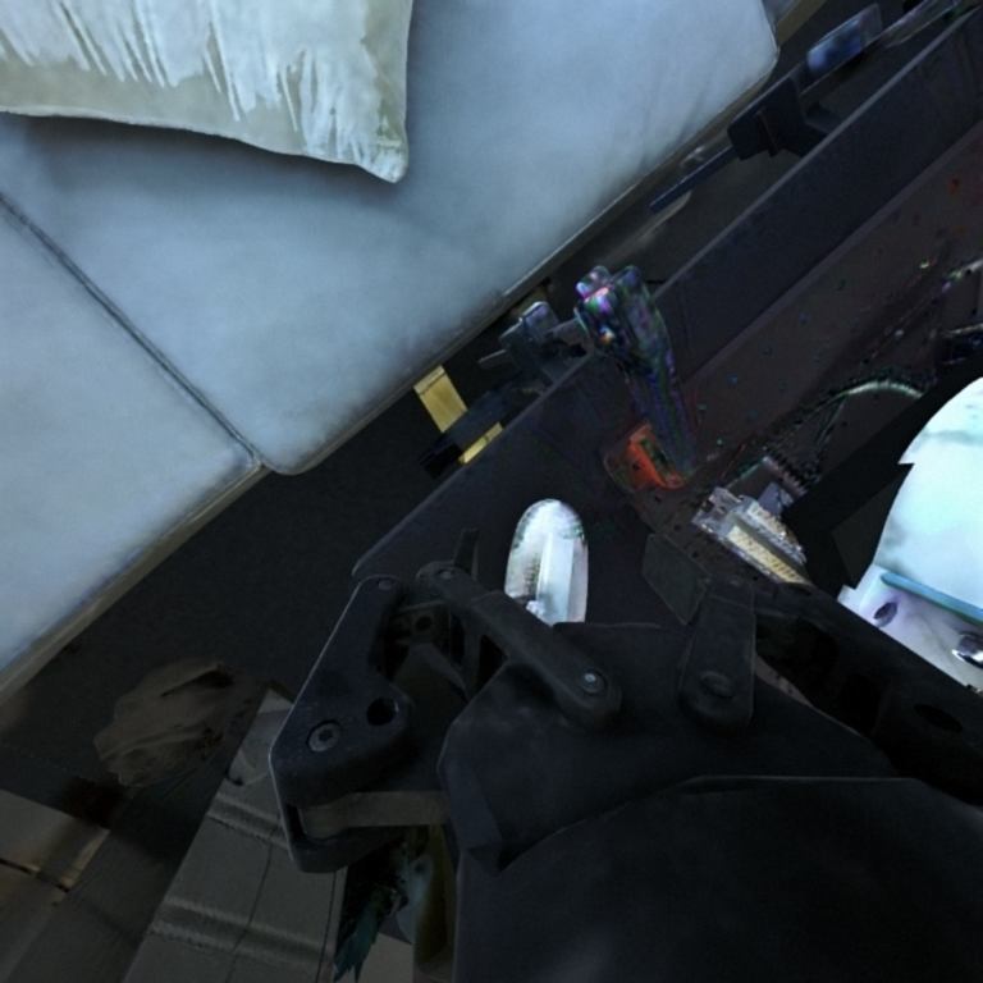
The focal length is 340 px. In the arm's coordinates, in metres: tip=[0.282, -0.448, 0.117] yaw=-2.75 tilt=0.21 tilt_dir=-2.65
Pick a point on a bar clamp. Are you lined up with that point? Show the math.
Bar clamp: pixel (780, 124)
Spot straight below the gripper: (539, 520)
Error right in the picture ≈ 0.189 m
Error up in the picture ≈ 0.256 m
Picture right, in the arm's axes = (cos(yaw), sin(yaw)) = (cos(-2.75), sin(-2.75)) = (-0.924, -0.382)
Picture up, in the arm's axes = (-sin(yaw), cos(yaw)) = (0.382, -0.924)
Move = error right × picture right + error up × picture up = 0.189 × (-0.924, -0.382) + 0.256 × (0.382, -0.924) = (-0.077, -0.309) m
New position = tip + move = (0.282, -0.448) + (-0.077, -0.309) = (0.205, -0.757) m
Length of the move = √((-0.077)² + (-0.309)²) = 0.318 m
Lined up (within 0.02 m)? 0.318 ≥ 0.02, so no
